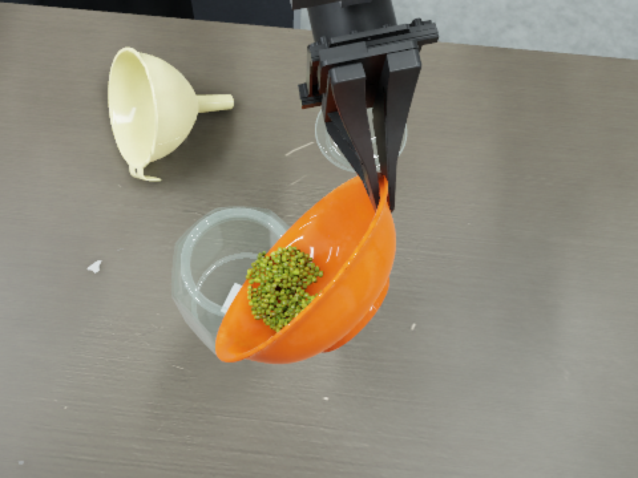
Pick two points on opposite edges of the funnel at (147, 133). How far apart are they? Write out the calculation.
Actual size ≈ 11.3 cm
Edges: (129, 169), (179, 71)
Size in the image = √((179 - 129)² + (169 - 71)²) = 110 px
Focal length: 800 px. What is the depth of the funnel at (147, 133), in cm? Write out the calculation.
Depth = focal length × actual size / size in the image = 800 × 11.3 / 110 = 82.2 cm
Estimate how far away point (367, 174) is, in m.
0.54
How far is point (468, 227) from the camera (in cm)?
81.3
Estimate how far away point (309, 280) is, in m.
0.64
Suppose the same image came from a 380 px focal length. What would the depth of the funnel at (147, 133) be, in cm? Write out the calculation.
Depth = focal length × actual size / size in the image = 380 × 11.3 / 110 = 39.0 cm
